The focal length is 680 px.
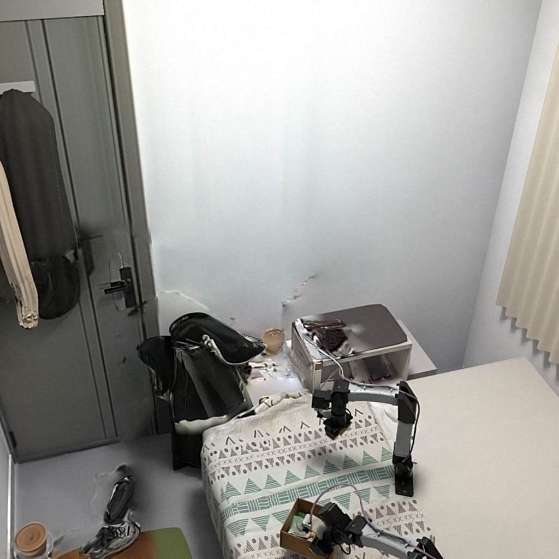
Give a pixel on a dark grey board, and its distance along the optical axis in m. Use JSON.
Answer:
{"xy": [381, 332], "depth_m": 3.061}

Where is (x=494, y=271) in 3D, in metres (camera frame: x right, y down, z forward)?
(1.087, -0.043, 3.448)

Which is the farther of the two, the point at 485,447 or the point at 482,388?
the point at 482,388

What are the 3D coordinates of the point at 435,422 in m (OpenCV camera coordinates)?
(0.665, 0.609, 2.913)

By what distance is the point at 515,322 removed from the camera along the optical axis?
335.0cm

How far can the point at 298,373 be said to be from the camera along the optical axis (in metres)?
3.156

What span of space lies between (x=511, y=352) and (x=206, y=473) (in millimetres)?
1655

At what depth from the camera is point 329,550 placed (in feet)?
7.193

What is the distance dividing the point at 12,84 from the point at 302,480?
179.1 centimetres

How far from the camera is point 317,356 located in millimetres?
2926

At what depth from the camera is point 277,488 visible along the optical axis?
264.4cm

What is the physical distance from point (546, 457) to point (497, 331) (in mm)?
882

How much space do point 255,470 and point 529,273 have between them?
146.9cm

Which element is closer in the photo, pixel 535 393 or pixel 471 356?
pixel 535 393

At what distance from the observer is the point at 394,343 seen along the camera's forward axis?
300.1 cm

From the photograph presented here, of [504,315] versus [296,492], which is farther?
[504,315]

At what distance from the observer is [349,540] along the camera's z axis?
2.066 meters

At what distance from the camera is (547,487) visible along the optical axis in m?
2.643
